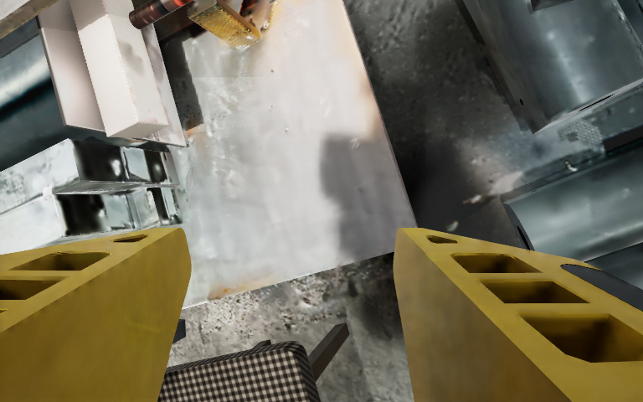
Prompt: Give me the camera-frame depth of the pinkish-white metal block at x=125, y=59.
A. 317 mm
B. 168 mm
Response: A

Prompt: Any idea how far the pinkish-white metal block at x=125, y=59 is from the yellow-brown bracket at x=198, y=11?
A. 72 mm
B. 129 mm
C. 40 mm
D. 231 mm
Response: A

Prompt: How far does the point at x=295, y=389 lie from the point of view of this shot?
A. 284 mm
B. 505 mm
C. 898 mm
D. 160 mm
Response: B

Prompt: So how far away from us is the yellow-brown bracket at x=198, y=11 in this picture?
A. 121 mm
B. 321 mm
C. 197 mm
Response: B

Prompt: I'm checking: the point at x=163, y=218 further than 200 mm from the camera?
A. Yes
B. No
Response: A

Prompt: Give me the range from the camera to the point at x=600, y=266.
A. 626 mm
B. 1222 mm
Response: A

